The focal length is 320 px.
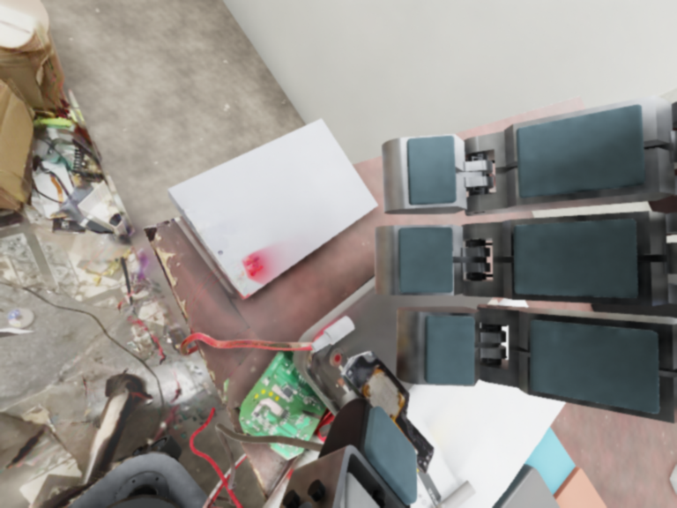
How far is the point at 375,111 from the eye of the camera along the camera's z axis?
89.9cm

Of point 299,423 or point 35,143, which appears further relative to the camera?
point 35,143

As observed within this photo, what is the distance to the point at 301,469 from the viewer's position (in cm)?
8.7

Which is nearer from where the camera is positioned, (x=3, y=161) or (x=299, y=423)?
(x=299, y=423)

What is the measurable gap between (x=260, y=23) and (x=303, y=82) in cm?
23.1

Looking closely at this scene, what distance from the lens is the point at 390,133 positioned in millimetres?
904

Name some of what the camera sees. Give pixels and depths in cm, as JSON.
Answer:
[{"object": "light grey box", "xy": [299, 178], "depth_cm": 24.1}, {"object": "red cord", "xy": [204, 455], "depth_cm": 31.3}]

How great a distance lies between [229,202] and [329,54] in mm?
867

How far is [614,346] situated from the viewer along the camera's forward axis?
0.302ft

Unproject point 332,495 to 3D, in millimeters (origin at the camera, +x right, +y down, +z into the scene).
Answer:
(-1, 53, 71)

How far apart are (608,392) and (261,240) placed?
0.188 meters

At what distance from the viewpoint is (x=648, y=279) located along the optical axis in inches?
3.53

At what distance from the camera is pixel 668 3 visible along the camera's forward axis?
437mm

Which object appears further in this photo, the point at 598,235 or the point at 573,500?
the point at 573,500

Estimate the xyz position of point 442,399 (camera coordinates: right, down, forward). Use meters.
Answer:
(0.072, 0.101, 0.223)

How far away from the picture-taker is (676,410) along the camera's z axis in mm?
87

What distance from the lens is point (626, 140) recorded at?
0.089 m

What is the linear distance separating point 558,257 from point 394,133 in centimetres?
86.6
